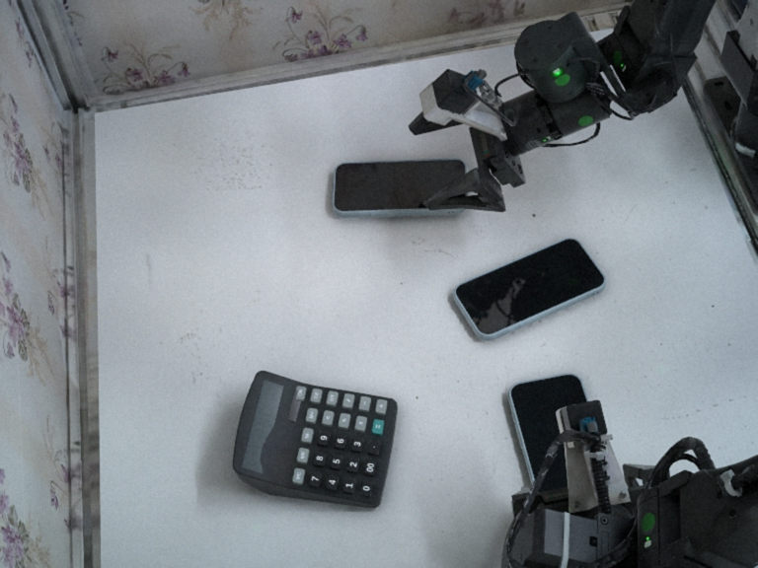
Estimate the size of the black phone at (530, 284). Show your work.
Actual span ~ 14.4 cm
Endpoints: (468, 312), (591, 259)
Span in pixels = sqrt((591 - 468)**2 + (312 - 259)**2) = 134 px
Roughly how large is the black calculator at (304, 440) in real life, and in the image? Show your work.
Actual span ~ 14.8 cm
Endpoints: (238, 426), (390, 459)
Span in pixels = sqrt((390 - 238)**2 + (459 - 426)**2) = 156 px
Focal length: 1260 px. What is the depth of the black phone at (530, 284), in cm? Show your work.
Depth = focal length * actual span / span in pixels = 1260 * 14.4 / 134 = 135.4 cm
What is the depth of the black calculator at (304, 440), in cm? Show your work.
Depth = focal length * actual span / span in pixels = 1260 * 14.8 / 156 = 119.5 cm
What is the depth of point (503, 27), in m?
1.61
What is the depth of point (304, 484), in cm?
117.8
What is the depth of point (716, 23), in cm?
152.7
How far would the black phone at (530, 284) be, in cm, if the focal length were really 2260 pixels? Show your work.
Depth = focal length * actual span / span in pixels = 2260 * 14.4 / 134 = 242.9 cm
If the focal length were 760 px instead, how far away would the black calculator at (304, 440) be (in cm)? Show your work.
Depth = focal length * actual span / span in pixels = 760 * 14.8 / 156 = 72.1 cm
